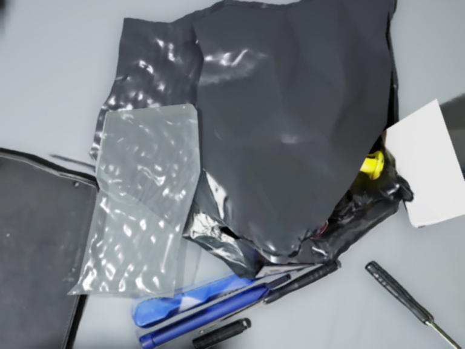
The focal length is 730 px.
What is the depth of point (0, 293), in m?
0.382
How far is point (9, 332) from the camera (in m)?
0.380
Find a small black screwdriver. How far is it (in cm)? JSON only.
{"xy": [373, 272], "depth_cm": 40.1}
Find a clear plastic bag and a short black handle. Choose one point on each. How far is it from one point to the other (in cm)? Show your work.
Clear plastic bag: at (146, 191), depth ≈ 37.9 cm
Short black handle: at (241, 326), depth ≈ 38.8 cm
Difference across the image ≈ 8.7 cm
Depth difference = 38.8 - 37.9 = 0.9 cm
Straight-line distance = √(difference across the image² + depth difference²) = √(8.7² + 0.9²) = 8.7 cm
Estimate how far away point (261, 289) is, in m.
0.391
